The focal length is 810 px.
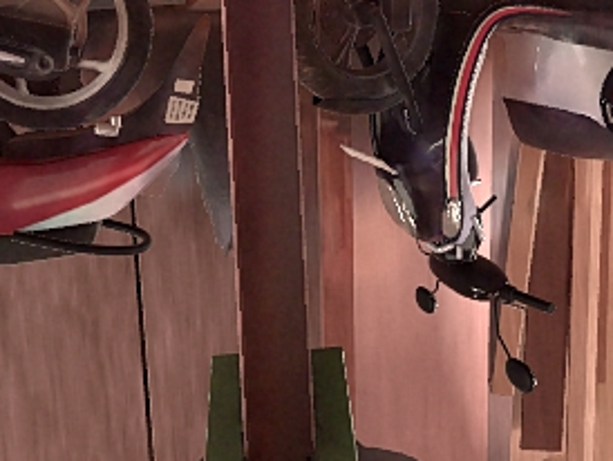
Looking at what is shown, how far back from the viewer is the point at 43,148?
1796mm

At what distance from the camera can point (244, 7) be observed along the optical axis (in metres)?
0.120

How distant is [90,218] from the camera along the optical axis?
1840 mm

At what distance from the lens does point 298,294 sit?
0.412 ft

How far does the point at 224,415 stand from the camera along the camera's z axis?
138 mm

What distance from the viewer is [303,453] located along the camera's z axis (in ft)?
0.421

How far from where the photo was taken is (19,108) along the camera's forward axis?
1.811 meters

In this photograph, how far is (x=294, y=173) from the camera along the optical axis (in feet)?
0.406

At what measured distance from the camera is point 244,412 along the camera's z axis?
0.417ft
